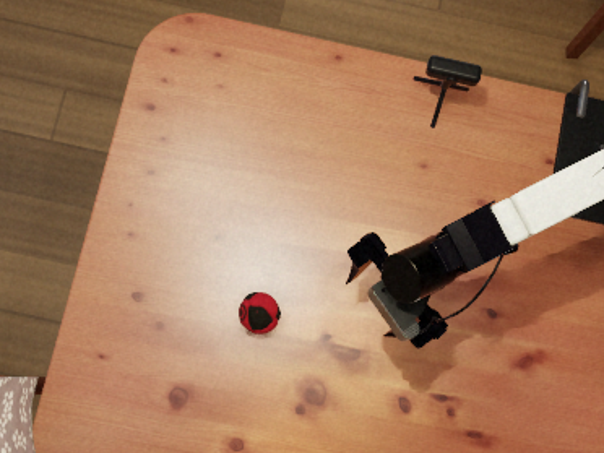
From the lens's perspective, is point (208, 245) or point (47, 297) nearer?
point (208, 245)

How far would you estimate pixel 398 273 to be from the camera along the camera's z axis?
3.276ft

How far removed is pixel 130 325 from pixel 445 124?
0.587 meters

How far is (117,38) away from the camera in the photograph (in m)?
2.140

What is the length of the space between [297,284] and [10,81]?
3.825ft

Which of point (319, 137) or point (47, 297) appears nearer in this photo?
point (319, 137)

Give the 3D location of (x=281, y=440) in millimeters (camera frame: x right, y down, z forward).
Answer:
(-30, 318, 1263)

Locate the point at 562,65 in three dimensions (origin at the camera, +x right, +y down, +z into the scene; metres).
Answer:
(0.673, -0.415, 2.156)

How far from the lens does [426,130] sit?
1355 millimetres

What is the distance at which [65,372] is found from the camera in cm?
127.4

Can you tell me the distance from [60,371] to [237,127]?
18.02 inches

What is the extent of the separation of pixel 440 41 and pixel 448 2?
11.1cm

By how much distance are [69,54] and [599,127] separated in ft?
4.413

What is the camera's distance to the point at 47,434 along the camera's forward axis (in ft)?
4.126

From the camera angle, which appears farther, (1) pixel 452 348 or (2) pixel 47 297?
(2) pixel 47 297

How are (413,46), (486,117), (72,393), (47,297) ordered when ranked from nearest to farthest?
(72,393) < (486,117) < (47,297) < (413,46)

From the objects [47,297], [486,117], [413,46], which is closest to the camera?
[486,117]

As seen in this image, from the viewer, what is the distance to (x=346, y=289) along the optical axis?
1.306 metres

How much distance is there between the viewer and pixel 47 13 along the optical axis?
214.7 cm

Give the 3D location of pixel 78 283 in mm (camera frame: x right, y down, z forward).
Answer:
(-338, 86, 1298)

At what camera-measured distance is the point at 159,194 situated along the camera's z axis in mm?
1326

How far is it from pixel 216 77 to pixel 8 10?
3.383 ft

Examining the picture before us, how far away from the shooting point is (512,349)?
1.295 meters
